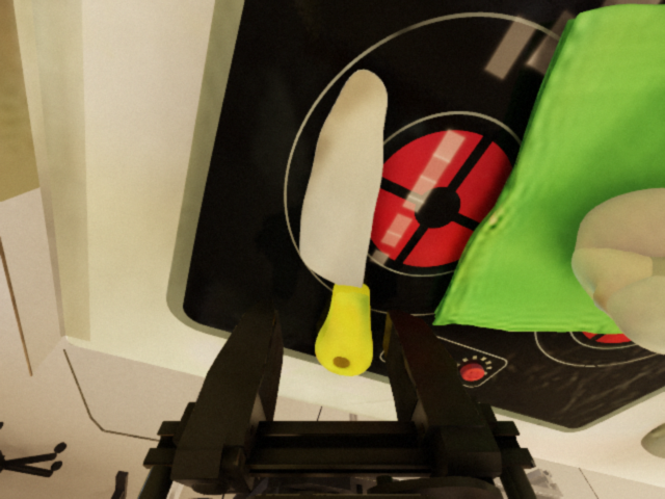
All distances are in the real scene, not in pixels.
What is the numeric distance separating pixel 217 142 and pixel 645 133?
0.124 m

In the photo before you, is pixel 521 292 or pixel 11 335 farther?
pixel 11 335

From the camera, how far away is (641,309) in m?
0.062

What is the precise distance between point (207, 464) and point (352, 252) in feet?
0.233

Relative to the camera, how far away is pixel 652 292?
0.202 ft

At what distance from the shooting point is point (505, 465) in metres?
0.068

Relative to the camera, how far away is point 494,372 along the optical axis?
14.9 centimetres

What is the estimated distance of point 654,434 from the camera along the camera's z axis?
0.192m

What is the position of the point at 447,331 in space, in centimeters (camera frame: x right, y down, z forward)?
(5.6, 4.0, 13.0)

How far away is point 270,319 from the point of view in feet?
0.308

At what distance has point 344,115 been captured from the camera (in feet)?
0.252

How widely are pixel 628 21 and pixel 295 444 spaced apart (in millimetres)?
132

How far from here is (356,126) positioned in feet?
0.254

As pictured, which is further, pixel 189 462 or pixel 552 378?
pixel 552 378

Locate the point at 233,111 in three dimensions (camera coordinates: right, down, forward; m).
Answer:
(-0.029, -0.041, 0.079)

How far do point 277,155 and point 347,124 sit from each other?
0.024m
